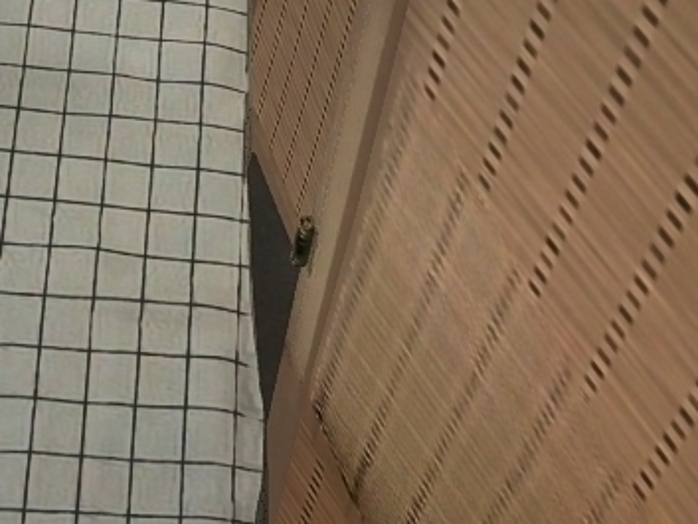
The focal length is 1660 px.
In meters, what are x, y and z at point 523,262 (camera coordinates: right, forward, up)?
(0.104, 0.997, 0.000)

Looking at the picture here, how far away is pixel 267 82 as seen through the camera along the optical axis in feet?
7.49

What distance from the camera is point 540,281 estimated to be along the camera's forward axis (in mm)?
987

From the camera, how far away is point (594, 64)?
0.86 m

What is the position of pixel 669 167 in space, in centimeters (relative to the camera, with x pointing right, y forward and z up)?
(16.2, 84.1, 4.8)

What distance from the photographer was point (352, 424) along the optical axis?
1.29m

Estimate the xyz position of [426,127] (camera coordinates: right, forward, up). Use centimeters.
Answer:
(4.8, 103.6, 8.3)

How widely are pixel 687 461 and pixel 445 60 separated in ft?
0.90

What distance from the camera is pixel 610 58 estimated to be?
0.85 metres

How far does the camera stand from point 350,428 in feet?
4.26

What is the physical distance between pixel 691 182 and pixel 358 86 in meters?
0.30

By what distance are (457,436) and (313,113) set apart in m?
1.03

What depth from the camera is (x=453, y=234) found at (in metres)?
1.06

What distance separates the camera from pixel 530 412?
1.05 m

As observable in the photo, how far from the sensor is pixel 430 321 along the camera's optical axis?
1.13m

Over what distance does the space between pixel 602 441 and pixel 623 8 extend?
28.7 centimetres
